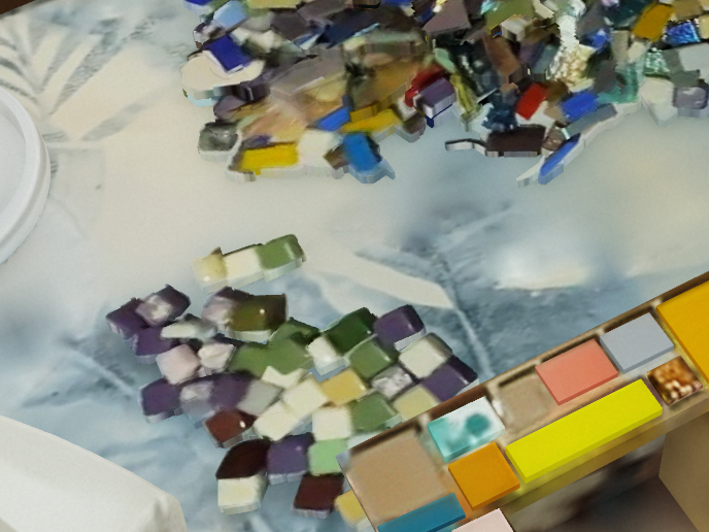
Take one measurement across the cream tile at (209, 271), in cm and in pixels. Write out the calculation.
Physical size ≈ 1.1 cm
Edge pixels: (194, 278), (223, 265)
Size in pixels = √((223 - 194)² + (278 - 265)²) = 32 px
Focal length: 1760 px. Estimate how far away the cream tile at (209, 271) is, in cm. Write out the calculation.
Distance = focal length × physical size / size in pixels = 1760 × 1.1 / 32 = 60.5 cm
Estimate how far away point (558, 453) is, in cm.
44.9
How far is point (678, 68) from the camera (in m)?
0.65
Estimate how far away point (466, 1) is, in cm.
66.8
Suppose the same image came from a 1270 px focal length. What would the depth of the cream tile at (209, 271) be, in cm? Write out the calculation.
Distance = focal length × physical size / size in pixels = 1270 × 1.1 / 32 = 43.7 cm
